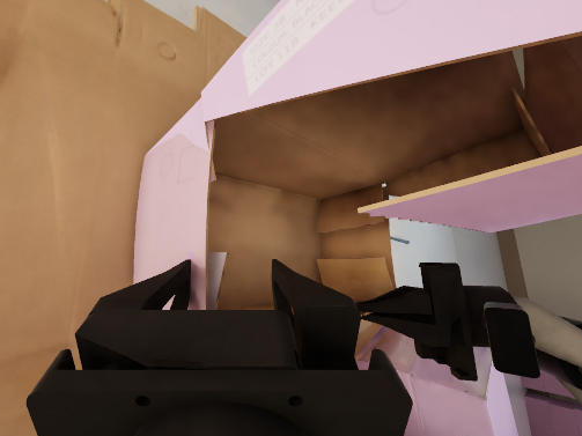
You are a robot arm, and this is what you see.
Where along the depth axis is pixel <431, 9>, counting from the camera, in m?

Approx. 0.091 m

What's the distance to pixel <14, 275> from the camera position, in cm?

Approx. 16.1 cm

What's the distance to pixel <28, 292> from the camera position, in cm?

Approx. 16.6 cm

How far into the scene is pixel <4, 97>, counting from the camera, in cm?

Approx. 15.8 cm

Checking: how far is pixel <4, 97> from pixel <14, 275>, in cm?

Approx. 12.5 cm

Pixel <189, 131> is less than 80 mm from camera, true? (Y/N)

N

